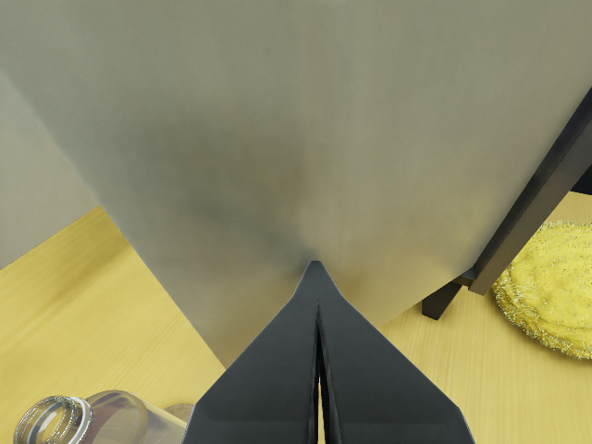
Q: distance between the spot at pixel (492, 44) and the spot at pixel (586, 394)?
A: 69.4cm
B: 229.5cm
C: 126.2cm
D: 38.2cm
-> D
Give me the direct distance from the spot at pixel (385, 432) to the spot at pixel (437, 90).
A: 2.2cm
B: 19.2cm
C: 4.6cm
D: 9.4cm
-> D
which is nearer, the spot at pixel (492, 44) or the spot at pixel (586, 394)
A: the spot at pixel (586, 394)
B: the spot at pixel (492, 44)
-> B
distance camera the spot at pixel (215, 298)
A: 9.7cm
B: 6.2cm
-> A
whether the spot at pixel (385, 432) is farther from the viewer than the spot at pixel (502, 241)
A: No
B: Yes
-> A
